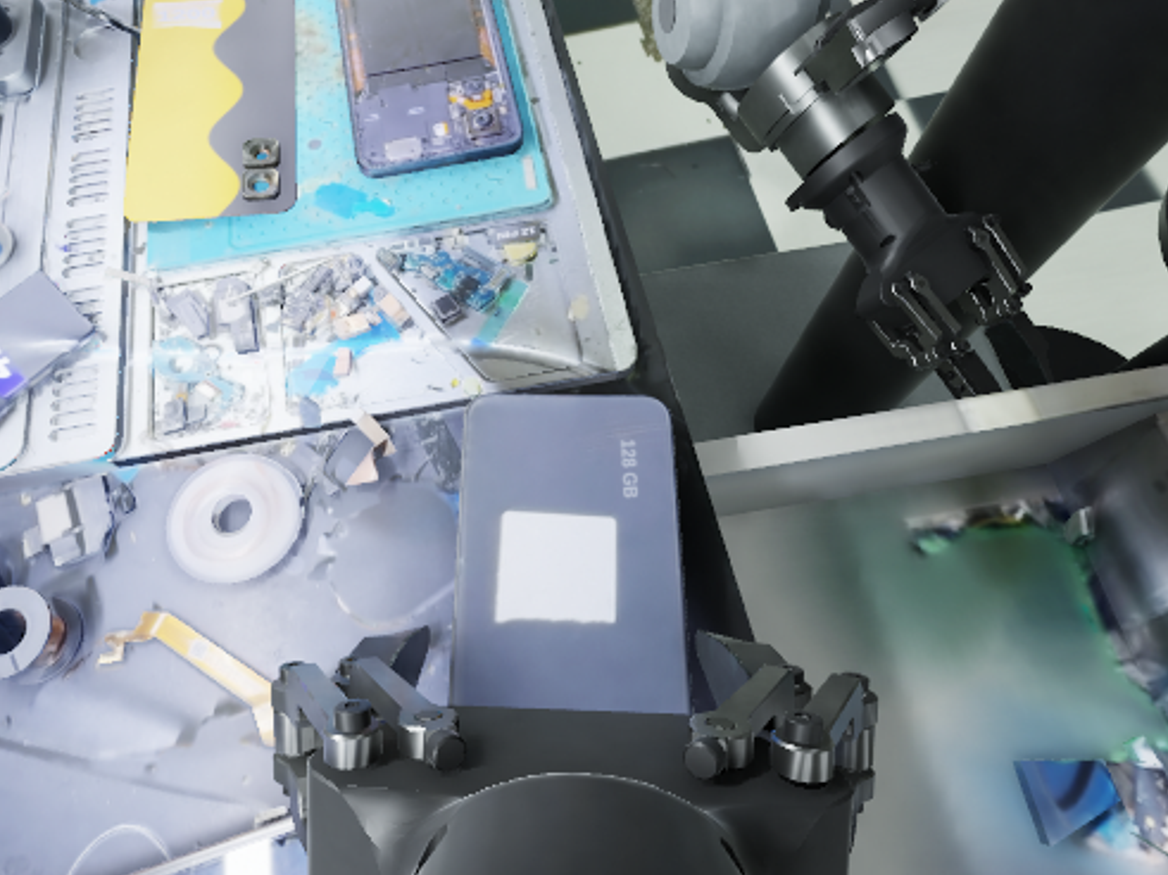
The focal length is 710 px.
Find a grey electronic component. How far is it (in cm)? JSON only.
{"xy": [84, 512], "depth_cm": 27.9}
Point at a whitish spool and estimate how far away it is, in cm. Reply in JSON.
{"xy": [286, 505], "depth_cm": 27.4}
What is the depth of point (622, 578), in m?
0.24
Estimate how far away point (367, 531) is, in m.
0.28
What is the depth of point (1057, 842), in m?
0.34
